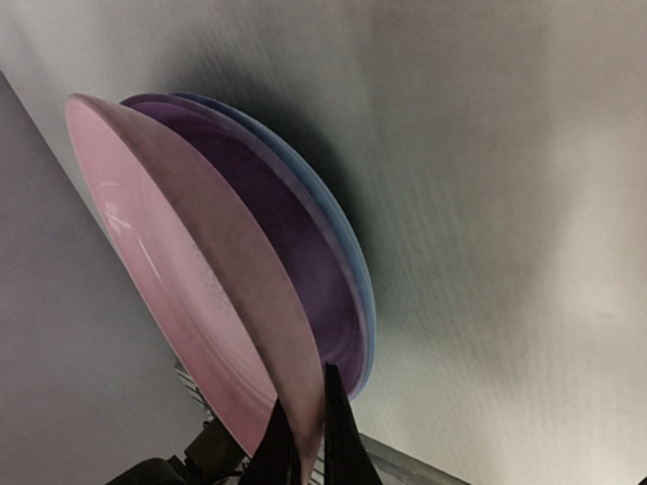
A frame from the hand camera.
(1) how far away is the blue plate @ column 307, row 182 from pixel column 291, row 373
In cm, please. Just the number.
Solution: 6
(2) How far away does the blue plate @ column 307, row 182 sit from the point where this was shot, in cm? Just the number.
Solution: 9
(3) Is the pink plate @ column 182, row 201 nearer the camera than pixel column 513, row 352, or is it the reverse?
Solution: pink plate @ column 182, row 201
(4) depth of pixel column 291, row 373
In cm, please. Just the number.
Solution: 7
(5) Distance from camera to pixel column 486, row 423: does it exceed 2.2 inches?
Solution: Yep
